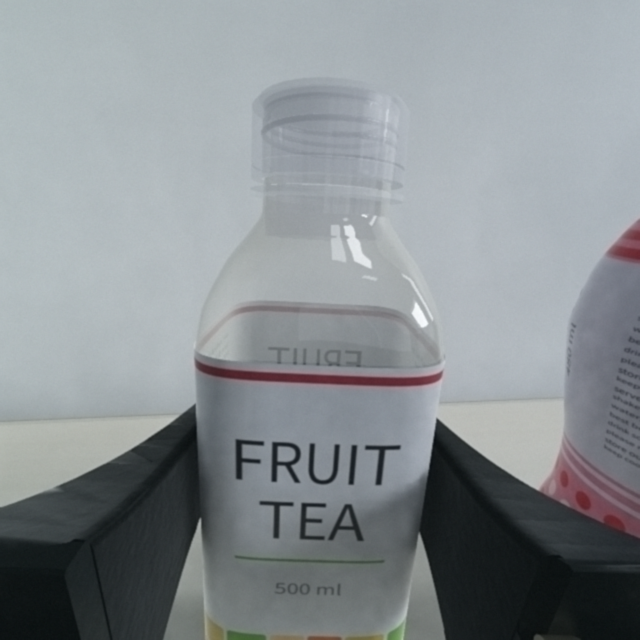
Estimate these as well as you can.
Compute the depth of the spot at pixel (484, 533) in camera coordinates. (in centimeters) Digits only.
6.5
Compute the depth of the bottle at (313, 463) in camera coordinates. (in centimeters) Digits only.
7.7
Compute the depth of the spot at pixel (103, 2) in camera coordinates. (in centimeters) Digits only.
20.6
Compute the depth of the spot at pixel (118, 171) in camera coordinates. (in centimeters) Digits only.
23.5
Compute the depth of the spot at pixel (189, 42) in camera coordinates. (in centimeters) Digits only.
21.7
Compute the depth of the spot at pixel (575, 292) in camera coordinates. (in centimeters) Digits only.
30.7
